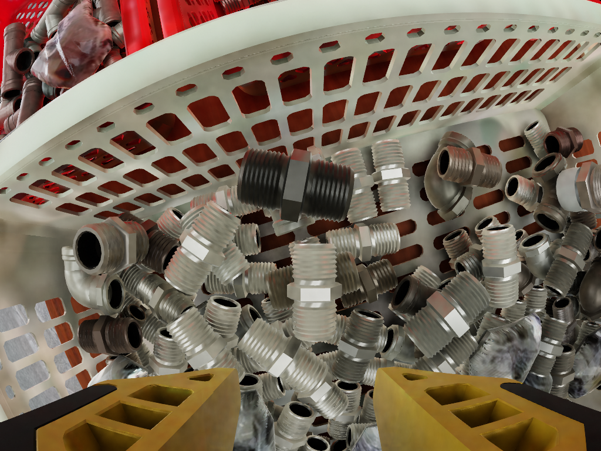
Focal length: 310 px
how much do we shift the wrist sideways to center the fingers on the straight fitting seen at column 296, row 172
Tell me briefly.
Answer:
It's 0.003 meters to the left.
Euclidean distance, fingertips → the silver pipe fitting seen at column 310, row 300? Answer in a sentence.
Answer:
The fingertips are 0.047 meters from the silver pipe fitting seen at column 310, row 300.
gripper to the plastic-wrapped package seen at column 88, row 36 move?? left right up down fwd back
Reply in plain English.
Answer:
About 0.157 meters to the left, 0.164 meters up and 0.113 meters forward.
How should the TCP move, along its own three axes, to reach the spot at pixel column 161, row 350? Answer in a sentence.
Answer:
Move 0.079 meters to the left, 0.039 meters down and 0.065 meters forward.
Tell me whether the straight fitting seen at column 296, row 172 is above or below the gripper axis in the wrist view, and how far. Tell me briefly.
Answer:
0.056 meters up.
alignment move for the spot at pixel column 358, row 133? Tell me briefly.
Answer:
Jog 0.038 meters to the right and 0.080 meters up.
